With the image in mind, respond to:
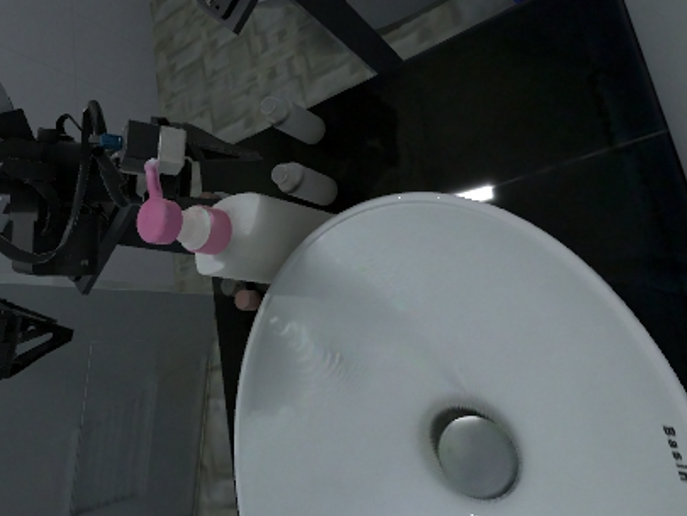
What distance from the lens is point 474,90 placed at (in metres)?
0.507

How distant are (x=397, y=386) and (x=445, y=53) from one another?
33.3 centimetres

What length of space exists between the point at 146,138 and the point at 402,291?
238mm

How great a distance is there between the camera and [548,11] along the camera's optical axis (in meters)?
0.479

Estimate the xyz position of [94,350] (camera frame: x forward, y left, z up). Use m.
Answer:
(1.278, 0.634, -0.235)

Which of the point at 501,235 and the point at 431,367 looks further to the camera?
the point at 431,367

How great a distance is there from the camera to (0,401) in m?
1.091

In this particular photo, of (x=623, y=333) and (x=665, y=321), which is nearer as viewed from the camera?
(x=623, y=333)

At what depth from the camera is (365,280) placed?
0.431 metres

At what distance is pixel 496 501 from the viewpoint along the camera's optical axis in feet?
1.452

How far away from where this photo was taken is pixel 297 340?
464 mm

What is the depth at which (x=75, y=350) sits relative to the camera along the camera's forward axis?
123.7 centimetres

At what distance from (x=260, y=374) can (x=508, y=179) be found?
287 mm

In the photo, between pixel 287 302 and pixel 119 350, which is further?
pixel 119 350

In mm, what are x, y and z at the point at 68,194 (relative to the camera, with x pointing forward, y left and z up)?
(466, 257, 59)

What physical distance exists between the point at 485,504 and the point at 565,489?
0.237 ft

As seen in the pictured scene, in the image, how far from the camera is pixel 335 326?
46.2cm
